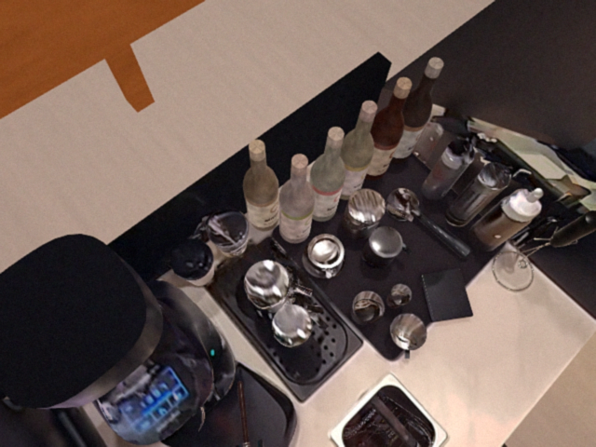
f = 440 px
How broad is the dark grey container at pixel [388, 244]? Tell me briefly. About 7.1 centimeters.
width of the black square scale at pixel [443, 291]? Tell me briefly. Something like 9.0 centimeters.
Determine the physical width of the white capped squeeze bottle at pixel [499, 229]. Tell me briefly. Something like 6.5 centimeters.
